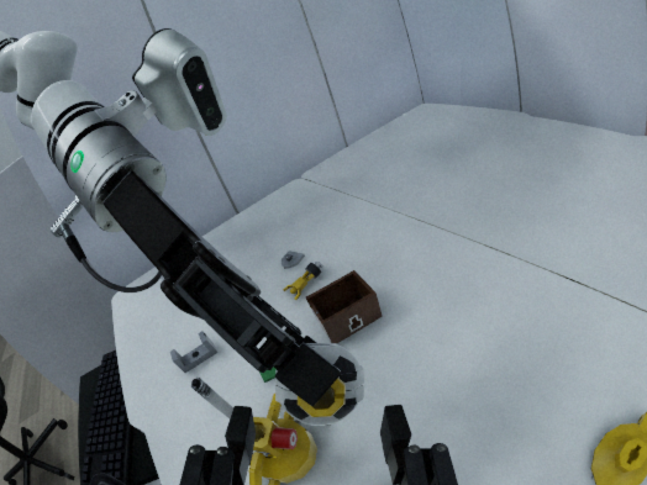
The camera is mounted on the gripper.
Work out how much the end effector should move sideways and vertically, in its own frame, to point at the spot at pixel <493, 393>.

Right by 19.1 centimeters / down by 13.4 centimeters

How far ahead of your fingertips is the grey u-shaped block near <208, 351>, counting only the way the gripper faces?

29.2 centimeters

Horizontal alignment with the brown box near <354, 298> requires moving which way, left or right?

Right

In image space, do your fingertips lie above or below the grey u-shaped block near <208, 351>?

Below

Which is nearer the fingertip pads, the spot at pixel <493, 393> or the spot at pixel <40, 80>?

The spot at pixel <493, 393>

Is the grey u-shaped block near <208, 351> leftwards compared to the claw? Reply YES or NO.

YES

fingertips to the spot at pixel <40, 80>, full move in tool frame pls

Left by 24.1 centimeters / up by 18.5 centimeters / forward by 11.5 centimeters

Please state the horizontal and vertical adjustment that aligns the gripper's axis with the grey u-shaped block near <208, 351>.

Left by 16.3 centimeters / down by 18.0 centimeters

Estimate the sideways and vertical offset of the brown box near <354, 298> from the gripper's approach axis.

Right by 5.7 centimeters / down by 10.1 centimeters

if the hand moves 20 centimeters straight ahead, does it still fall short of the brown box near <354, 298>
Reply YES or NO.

YES

